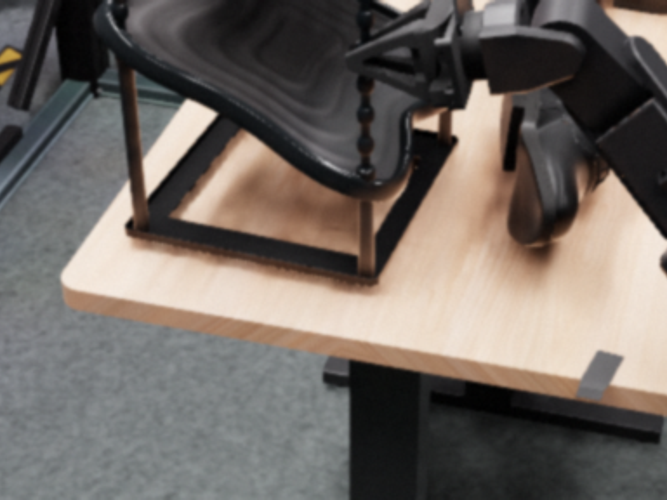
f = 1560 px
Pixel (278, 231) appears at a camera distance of 1.52 meters.
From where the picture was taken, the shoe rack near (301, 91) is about 1.43 meters away.
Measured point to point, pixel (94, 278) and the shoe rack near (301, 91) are 0.26 meters apart.
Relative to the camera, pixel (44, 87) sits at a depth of 3.13 meters.
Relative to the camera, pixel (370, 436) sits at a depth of 1.54 meters.
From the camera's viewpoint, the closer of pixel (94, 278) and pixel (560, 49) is pixel (560, 49).
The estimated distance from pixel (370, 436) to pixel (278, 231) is 0.22 meters.
